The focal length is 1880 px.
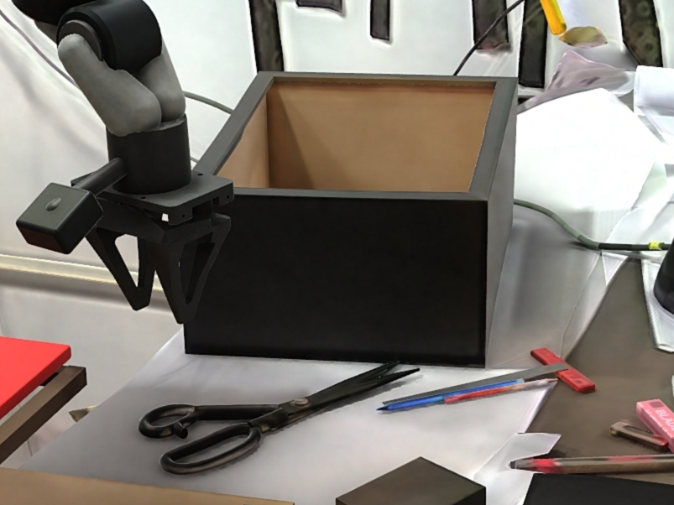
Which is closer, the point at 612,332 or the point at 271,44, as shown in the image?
the point at 612,332

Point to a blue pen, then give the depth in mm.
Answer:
(441, 396), 1539 mm

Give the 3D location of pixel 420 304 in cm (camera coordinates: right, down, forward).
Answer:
(7.0, 4.4, 158.8)

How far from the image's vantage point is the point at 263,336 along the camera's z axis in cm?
162.3

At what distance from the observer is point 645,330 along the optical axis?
167.4cm

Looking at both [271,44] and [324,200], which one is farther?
[271,44]

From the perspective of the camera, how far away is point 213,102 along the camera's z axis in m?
2.175

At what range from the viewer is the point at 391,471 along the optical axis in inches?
54.45

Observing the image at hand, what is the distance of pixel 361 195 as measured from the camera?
5.138ft

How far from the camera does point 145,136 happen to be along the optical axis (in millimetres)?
1277

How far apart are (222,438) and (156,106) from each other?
12.47 inches

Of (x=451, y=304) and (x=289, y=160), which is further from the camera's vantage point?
(x=289, y=160)

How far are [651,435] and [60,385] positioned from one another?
0.999 metres

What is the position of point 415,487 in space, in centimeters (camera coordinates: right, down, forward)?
(5.6, 17.0, 135.8)

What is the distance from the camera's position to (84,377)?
2.324 meters

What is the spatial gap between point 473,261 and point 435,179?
363mm

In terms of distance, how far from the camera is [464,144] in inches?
74.82

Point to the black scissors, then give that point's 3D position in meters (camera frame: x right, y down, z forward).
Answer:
[254,413], at (-0.066, 0.129, 1.514)

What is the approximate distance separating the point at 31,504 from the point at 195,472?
128 millimetres
